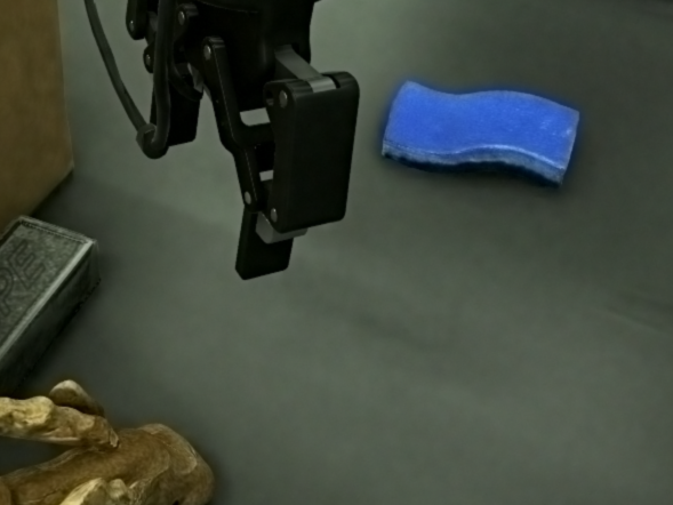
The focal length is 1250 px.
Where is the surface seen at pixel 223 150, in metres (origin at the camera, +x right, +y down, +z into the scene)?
(-0.070, -0.063, 0.767)

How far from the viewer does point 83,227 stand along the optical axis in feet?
2.321

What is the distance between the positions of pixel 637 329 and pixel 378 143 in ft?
0.659

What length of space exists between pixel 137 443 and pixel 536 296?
259 mm

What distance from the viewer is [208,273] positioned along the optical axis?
68.8cm

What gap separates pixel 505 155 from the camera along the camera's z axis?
29.87 inches

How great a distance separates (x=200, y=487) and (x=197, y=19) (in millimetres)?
210

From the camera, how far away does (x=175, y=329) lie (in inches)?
25.84

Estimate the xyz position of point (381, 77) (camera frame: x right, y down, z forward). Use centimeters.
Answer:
(3.0, -11.8, 83.5)

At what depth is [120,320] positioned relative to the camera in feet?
2.159

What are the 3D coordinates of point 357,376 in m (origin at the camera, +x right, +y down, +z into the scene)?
(0.010, 0.063, 0.643)

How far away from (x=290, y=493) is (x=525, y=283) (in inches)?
7.67

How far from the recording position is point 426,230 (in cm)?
72.8

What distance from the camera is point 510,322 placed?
67.9cm

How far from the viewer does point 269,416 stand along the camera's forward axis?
2.033 ft

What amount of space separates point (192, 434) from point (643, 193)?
1.070 ft

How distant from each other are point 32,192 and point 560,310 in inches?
11.87

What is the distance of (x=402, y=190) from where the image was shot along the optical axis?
0.752 meters
